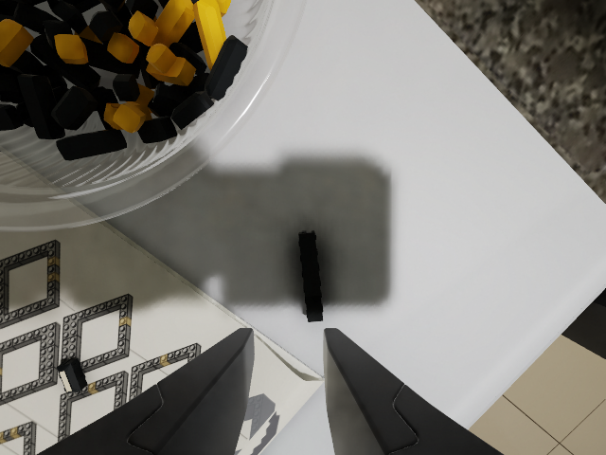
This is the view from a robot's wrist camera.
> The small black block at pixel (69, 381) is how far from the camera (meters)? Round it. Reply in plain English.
The depth at the small black block at pixel (69, 381) is 0.14 meters.
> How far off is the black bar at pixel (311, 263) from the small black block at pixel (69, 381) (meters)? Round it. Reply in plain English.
The vector from the small black block at pixel (69, 381) to the black bar at pixel (311, 263) has a length of 0.12 meters.
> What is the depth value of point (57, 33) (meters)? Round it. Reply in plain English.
The z-distance from the camera to point (57, 33) is 0.11 meters.
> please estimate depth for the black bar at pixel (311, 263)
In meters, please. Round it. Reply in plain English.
From the lens, the black bar at pixel (311, 263) is about 0.13 meters away.
